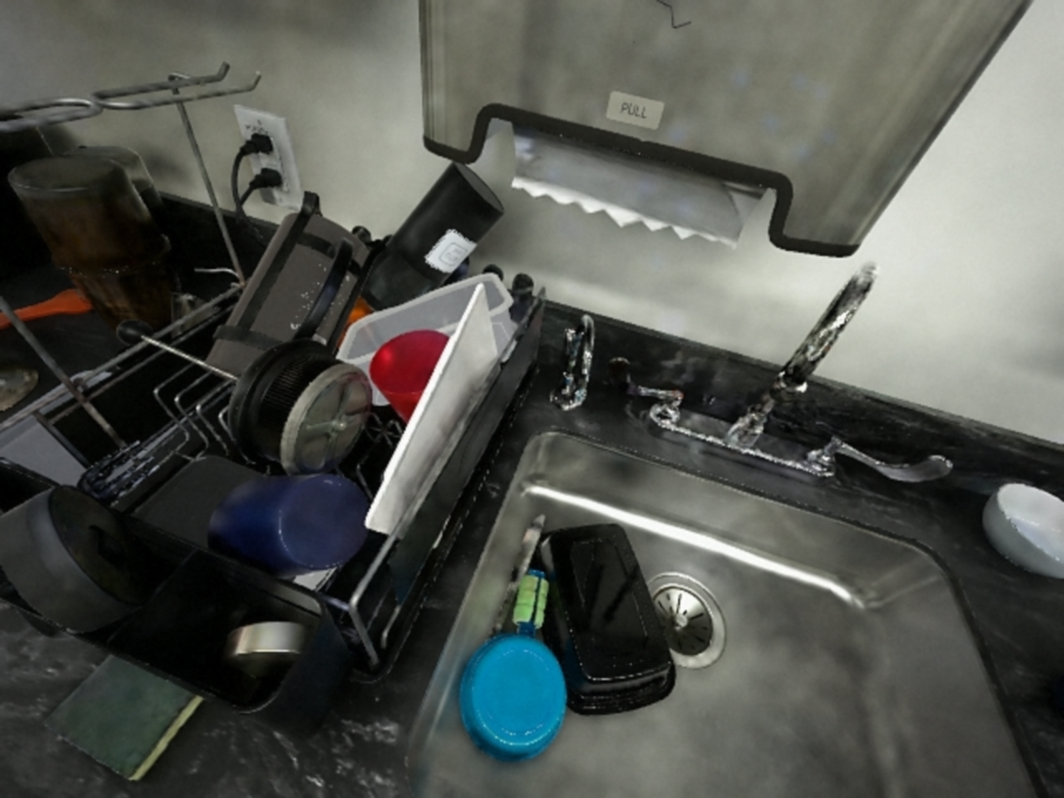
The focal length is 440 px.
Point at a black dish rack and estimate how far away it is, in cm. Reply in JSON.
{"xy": [366, 614], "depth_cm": 38.8}
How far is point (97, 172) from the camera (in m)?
0.483
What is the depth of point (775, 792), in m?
0.464
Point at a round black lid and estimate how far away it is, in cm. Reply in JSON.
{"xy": [330, 411], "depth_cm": 32.6}
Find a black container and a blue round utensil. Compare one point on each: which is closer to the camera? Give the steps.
Black container: pixel (620, 617), depth ≈ 52.1 cm
Blue round utensil: pixel (502, 709), depth ≈ 44.3 cm
Comparison: 44.3 < 52.1
Answer: blue round utensil
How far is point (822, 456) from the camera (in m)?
0.561
